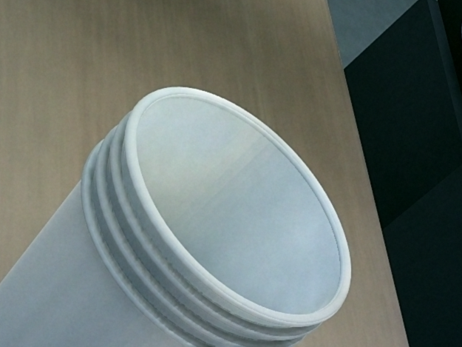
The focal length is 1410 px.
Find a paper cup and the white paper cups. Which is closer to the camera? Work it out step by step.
Paper cup: at (211, 316), depth ~ 33.7 cm
White paper cups: at (231, 233), depth ~ 40.5 cm
Depths: 33.7 < 40.5
Answer: paper cup
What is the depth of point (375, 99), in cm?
80.4
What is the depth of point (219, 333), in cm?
34.2
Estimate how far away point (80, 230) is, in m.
0.355
